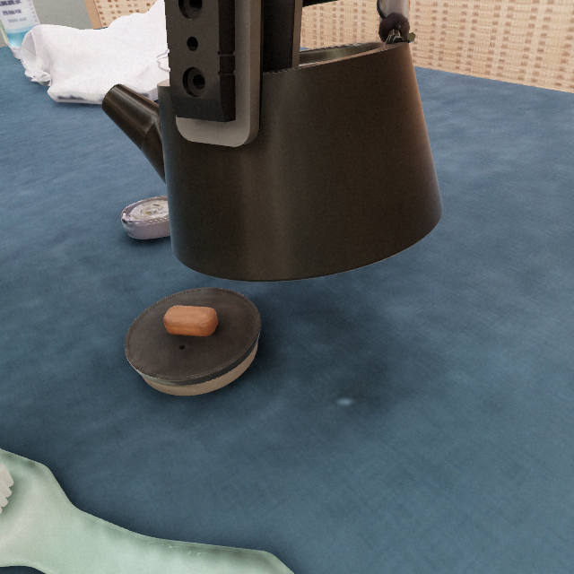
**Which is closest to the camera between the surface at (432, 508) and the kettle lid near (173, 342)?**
the surface at (432, 508)

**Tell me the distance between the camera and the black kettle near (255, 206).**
about 130 millimeters

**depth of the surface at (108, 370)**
about 210 millimeters

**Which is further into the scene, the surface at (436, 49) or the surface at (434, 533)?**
the surface at (436, 49)

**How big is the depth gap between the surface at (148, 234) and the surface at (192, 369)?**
about 103 millimeters

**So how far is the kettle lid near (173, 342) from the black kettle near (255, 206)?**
about 90 millimeters

